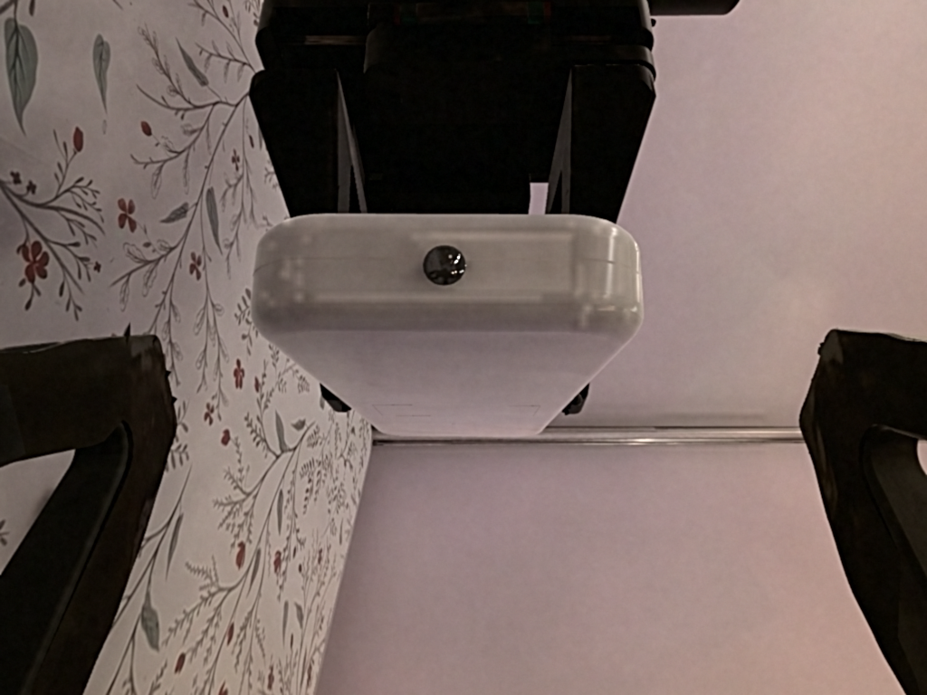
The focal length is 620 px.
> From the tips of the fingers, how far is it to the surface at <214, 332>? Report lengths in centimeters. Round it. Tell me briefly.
My estimate: 28 centimetres.
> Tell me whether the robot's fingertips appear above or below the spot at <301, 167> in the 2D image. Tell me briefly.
The robot's fingertips appear below the spot at <301, 167> in the 2D image.
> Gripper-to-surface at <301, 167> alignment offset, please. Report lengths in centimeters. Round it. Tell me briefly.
4 centimetres to the left and 1 centimetre up.
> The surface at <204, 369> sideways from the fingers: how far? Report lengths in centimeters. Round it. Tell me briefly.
Should be 14 centimetres to the left.
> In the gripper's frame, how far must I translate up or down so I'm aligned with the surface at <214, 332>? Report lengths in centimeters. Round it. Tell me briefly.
Move 10 centimetres down.
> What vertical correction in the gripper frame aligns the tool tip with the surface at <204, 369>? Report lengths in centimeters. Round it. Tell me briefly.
You'd move 11 centimetres down.
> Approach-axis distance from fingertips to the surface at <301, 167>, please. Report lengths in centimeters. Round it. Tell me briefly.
That'd be 8 centimetres.
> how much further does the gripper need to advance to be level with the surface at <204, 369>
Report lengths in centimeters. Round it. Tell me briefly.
21 centimetres more.
